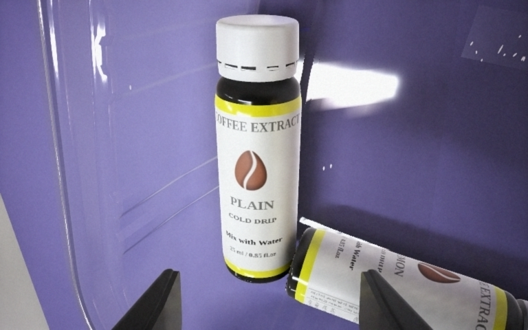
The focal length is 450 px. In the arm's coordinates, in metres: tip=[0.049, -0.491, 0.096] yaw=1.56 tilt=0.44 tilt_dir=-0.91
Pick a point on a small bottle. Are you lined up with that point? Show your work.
Small bottle: at (266, 122)
Going straight down, the gripper lands at: (337, 160)
Offset right in the image ≈ -0.014 m
Offset up in the image ≈ 0.019 m
Image right, in the arm's axes = (cos(yaw), sin(yaw)) = (cos(1.56), sin(1.56)) = (0.011, 1.000)
Image up, in the arm's axes = (-sin(yaw), cos(yaw)) = (-1.000, 0.011)
Move = offset right × image right + offset up × image up = -0.014 × (0.011, 1.000) + 0.019 × (-1.000, 0.011) = (-0.019, -0.014) m
Goal = tip + move = (0.049, -0.491) + (-0.019, -0.014) = (0.030, -0.505) m
Length of the move = √((-0.019)² + (-0.014)²) = 0.024 m
Lined up (within 0.02 m)? 0.024 ≥ 0.02, so no
